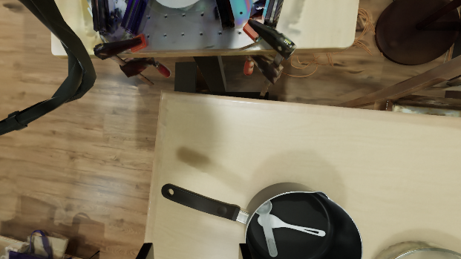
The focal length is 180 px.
Tell me the up/down offset of the black pot located at (340,258) relative to the end effector's line of sight in the wrist image.
1. up: 164 millimeters
2. down: 164 millimeters
Answer: 2. down: 164 millimeters
How deep is the black pot located at (340,258) relative to the fingertips, in the gripper's pointing direction?
1. 94 millimeters
2. 188 millimeters
3. 376 millimeters
Answer: 2. 188 millimeters
Give the distance from the end effector fingertips to the white spoon located at (275,221).
1. 327 millimeters
2. 175 millimeters
Answer: 1. 327 millimeters
Does the measuring spoon located at (264,212) lie on the left-hand or right-hand side of the gripper?
1. right
2. left
Answer: 1. right
